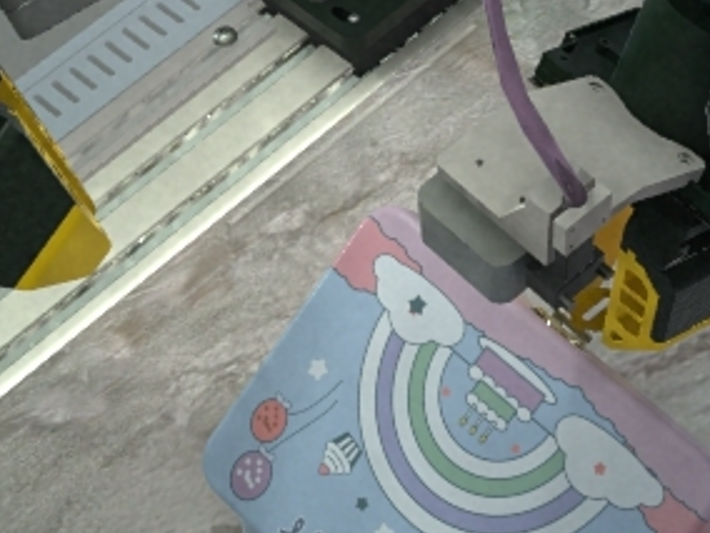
Question: Is the distance from the camera to pixel (393, 111) greater than the distance to pixel (656, 271)?
(A) No
(B) Yes
Answer: B

Question: Is the distance from the camera to pixel (616, 46) greater than the distance to pixel (41, 446)?
(A) Yes
(B) No
Answer: B

Question: Is the distance from the camera to pixel (301, 409) greater than the distance to pixel (103, 351)?
(A) Yes
(B) No
Answer: B

Question: Find the depth of pixel (413, 381).
(A) 31.2 in
(B) 55.6 in
(C) 176.5 in
(D) 99.1 in
Answer: A

